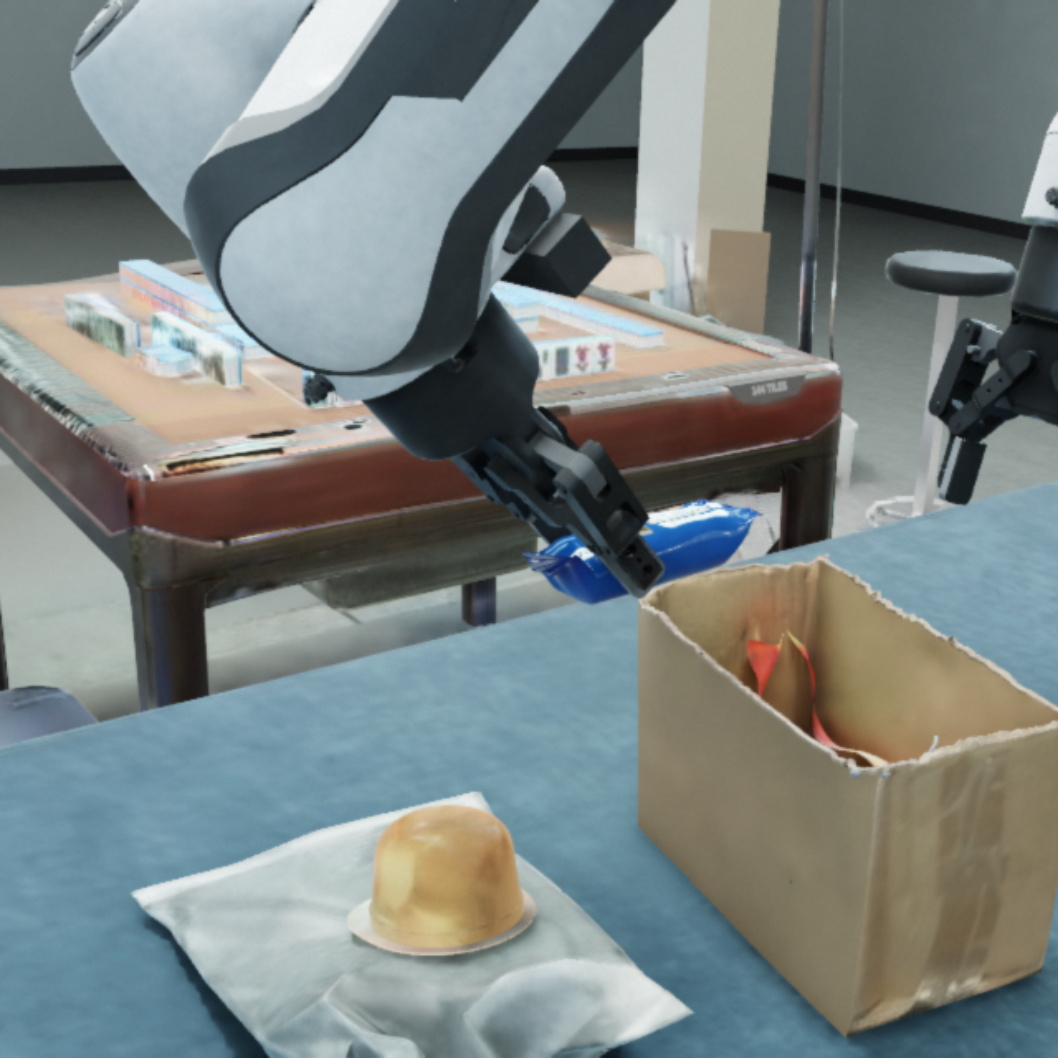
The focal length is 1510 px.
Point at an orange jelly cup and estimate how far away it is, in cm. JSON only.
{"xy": [415, 903], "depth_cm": 71.0}
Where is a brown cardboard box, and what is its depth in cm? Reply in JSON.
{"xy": [718, 769], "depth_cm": 83.0}
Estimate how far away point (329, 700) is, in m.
1.07
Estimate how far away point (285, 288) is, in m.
0.47
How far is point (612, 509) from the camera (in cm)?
67.3
